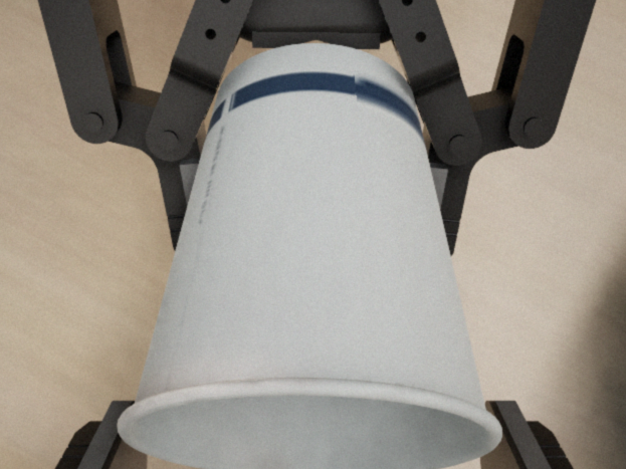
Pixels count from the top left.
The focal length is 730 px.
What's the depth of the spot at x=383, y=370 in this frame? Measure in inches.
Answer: 5.0 inches
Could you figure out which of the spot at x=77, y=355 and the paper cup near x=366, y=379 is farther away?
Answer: the spot at x=77, y=355
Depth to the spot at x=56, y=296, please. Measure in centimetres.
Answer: 33.1 centimetres
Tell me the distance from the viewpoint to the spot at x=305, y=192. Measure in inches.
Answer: 5.8 inches
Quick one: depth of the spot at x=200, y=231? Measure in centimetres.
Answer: 15.4 centimetres
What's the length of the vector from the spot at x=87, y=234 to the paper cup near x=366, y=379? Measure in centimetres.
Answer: 23.7 centimetres
